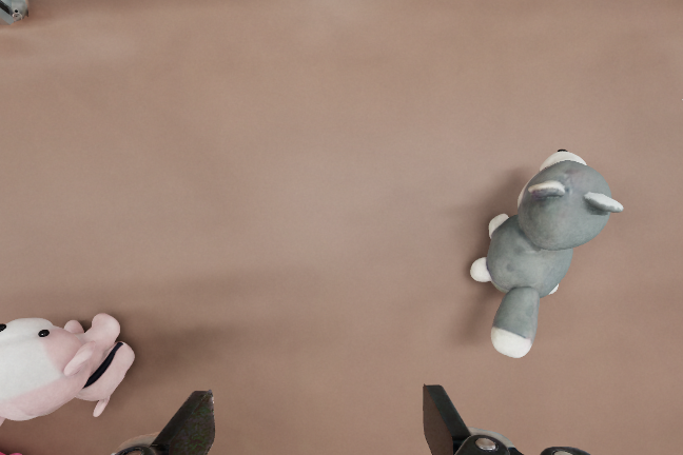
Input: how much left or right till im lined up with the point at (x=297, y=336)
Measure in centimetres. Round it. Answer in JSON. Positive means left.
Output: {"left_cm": 5}
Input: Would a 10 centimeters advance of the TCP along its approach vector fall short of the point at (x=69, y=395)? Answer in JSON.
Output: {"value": true}
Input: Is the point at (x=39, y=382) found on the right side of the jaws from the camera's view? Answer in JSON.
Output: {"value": false}
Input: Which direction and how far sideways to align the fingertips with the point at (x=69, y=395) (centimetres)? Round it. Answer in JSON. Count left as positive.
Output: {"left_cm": 31}
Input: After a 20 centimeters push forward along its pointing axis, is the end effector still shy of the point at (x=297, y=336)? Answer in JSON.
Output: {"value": true}
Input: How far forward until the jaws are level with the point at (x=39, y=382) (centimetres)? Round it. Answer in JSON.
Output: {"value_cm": 24}
